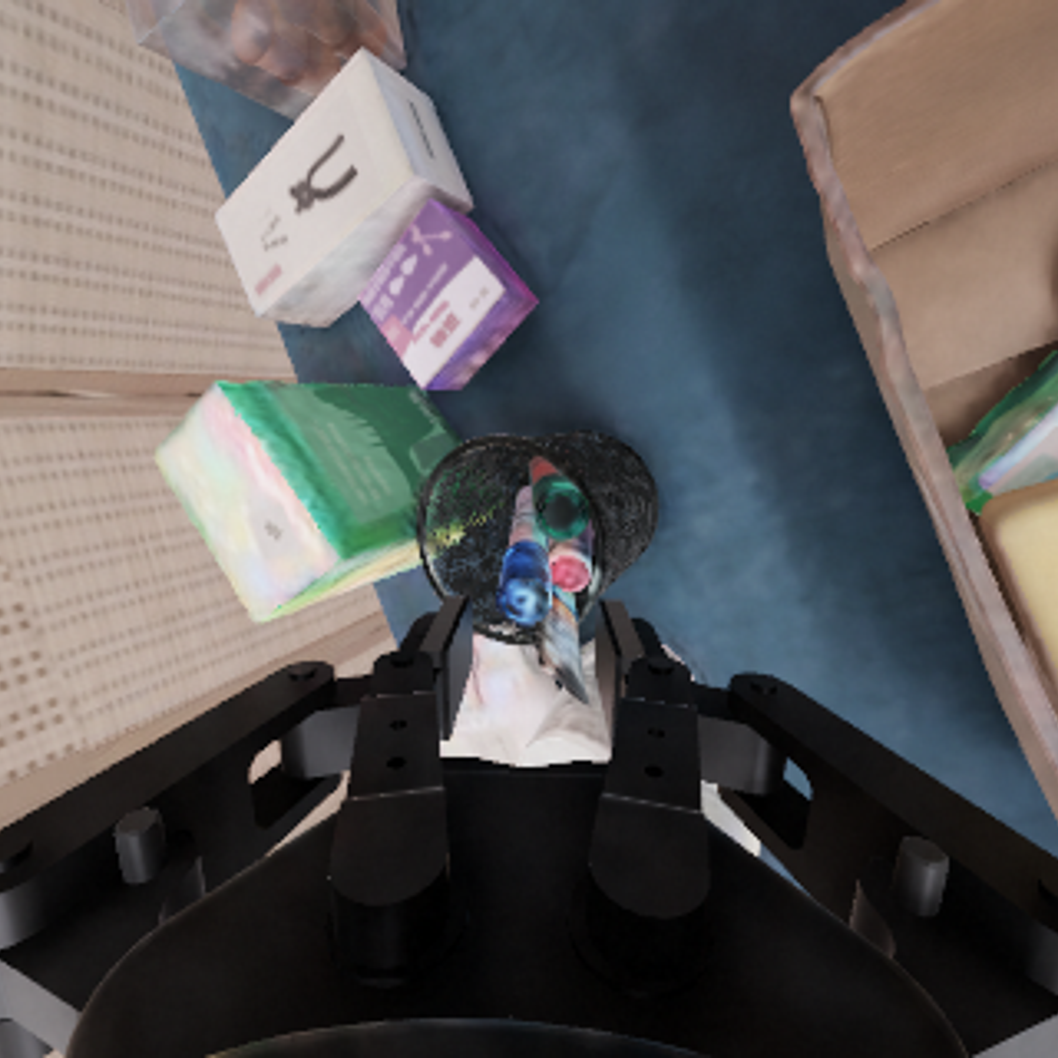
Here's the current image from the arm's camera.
I need the width of the purple small box at pixel (441, 289). [centimeters] No need to be exact. 7 centimeters.
What's the camera depth reading for the purple small box at pixel (441, 289) in centimeters? No need to be exact. 28 centimeters.
how far between the purple small box at pixel (441, 289) and the white box at pixel (342, 157)
[centimeters] No need to be exact. 8 centimeters.
From this vantage point, how far off is the white box at pixel (342, 157) in centimeters? No need to be exact. 27 centimeters.
